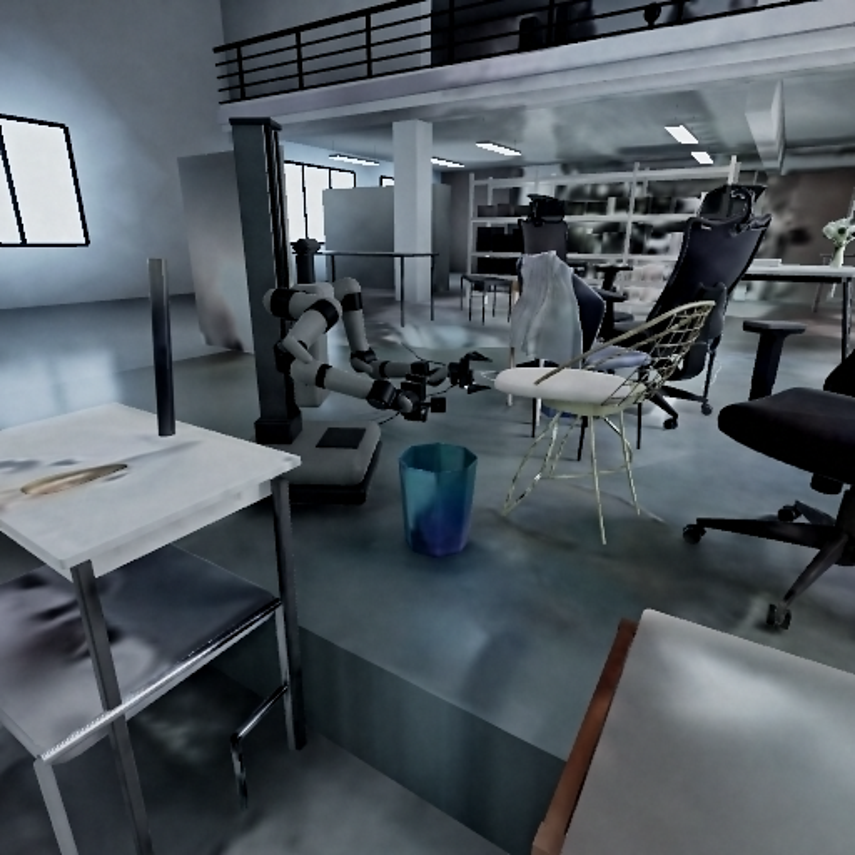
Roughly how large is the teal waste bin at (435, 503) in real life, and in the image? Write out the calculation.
Physical size: about 35.5 cm
Edges: (437, 442), (437, 557)
Size in pixels = 557 - 442 = 115 px
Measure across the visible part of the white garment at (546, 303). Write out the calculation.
Physical size: about 40.5 cm
Edges: (546, 252), (546, 359)
Size in pixels = 359 - 252 = 107 px
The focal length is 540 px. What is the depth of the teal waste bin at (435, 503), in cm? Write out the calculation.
Distance = focal length * physical size / size in pixels = 540 * 35.5 / 115 = 166.7 cm
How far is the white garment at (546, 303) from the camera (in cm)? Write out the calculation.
Distance = focal length * physical size / size in pixels = 540 * 40.5 / 107 = 204.4 cm
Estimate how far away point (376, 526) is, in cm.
177.3
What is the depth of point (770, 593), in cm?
145.0
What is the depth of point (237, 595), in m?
1.228
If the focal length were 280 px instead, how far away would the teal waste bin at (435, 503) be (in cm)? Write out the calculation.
Distance = focal length * physical size / size in pixels = 280 * 35.5 / 115 = 86.4 cm
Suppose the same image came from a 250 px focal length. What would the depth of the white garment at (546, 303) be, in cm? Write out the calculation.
Distance = focal length * physical size / size in pixels = 250 * 40.5 / 107 = 94.6 cm
